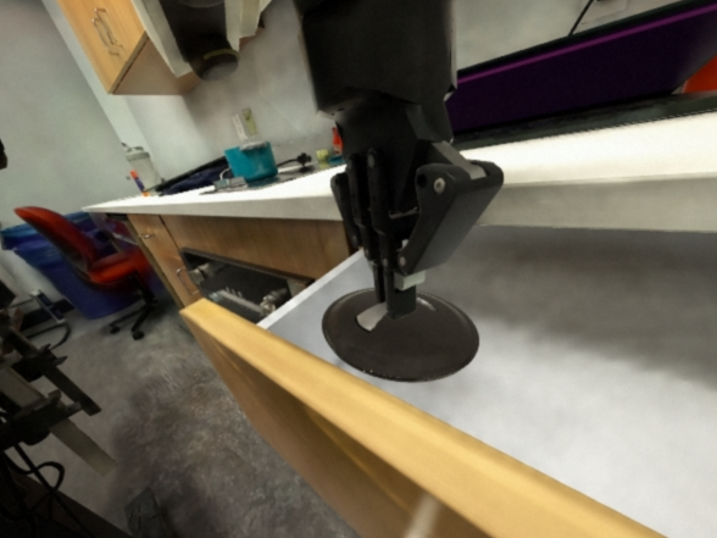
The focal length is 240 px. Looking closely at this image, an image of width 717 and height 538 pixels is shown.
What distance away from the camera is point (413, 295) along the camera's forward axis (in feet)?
0.55

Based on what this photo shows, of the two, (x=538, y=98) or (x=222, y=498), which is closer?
(x=538, y=98)

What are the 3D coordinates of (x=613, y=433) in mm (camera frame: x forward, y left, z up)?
(166, -171, -110)

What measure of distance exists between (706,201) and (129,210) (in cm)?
127.6

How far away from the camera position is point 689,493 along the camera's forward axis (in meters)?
0.14

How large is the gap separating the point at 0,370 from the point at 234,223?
0.34 meters

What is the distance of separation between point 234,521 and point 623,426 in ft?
3.35

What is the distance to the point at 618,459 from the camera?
0.15 m

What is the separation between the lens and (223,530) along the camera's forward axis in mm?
724

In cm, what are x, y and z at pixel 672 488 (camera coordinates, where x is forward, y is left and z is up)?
(13.9, -17.6, -12.3)

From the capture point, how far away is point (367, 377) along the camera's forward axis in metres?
0.24

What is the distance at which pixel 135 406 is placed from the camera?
1.19 meters

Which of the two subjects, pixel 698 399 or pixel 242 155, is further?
pixel 242 155

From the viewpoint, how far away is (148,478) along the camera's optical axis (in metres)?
0.89

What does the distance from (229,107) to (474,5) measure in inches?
46.65

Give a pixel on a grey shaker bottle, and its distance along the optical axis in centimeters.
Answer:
[140, 167], 112.4 centimeters

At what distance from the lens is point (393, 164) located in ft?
0.39

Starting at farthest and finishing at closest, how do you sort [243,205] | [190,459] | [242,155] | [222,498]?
1. [190,459]
2. [222,498]
3. [242,155]
4. [243,205]

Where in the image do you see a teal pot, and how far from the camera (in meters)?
(244,159), 0.569 meters
